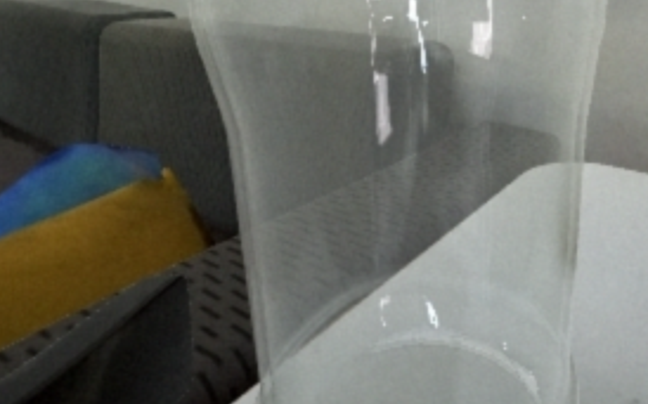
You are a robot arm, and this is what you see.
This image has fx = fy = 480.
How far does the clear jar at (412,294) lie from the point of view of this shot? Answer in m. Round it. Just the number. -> 0.09
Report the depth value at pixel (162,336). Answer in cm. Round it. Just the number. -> 9
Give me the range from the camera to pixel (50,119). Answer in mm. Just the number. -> 1097
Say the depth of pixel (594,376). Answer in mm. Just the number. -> 158
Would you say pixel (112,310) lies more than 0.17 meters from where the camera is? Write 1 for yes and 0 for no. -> 0
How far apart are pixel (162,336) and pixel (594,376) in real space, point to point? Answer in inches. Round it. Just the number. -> 5
